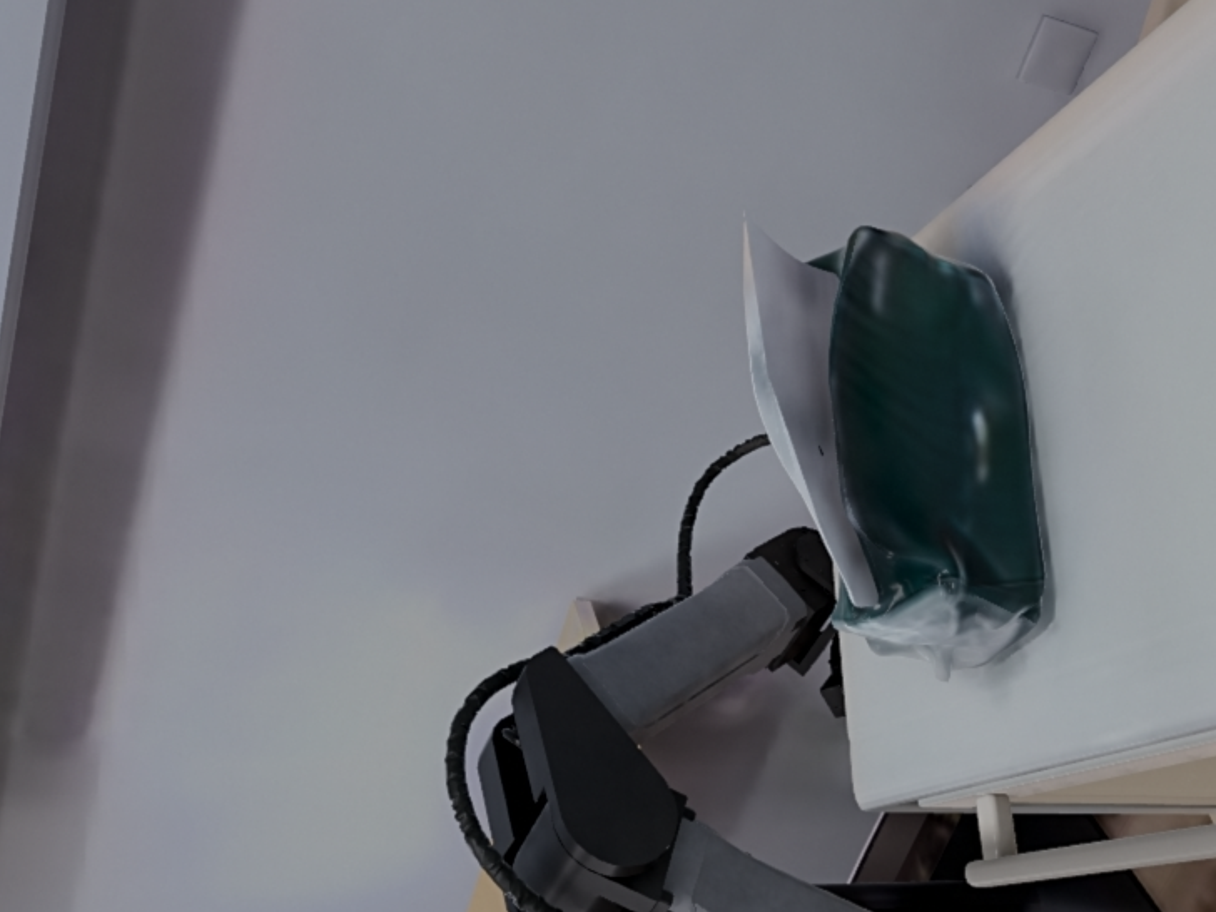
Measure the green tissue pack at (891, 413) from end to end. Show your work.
True size ≈ 17.8 cm
Endpoints: (872, 227), (917, 659)
Size in the image = √((917 - 872)² + (659 - 227)²) = 434 px
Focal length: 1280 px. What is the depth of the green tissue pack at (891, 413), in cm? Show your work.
Distance from the camera = focal length × true size / size in the image = 1280 × 17.8 / 434 = 52.5 cm
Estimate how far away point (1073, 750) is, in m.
0.475
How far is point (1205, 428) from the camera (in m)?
0.441
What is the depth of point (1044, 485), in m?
0.511
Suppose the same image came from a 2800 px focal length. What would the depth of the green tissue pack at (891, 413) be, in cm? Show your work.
Distance from the camera = focal length × true size / size in the image = 2800 × 17.8 / 434 = 114.8 cm
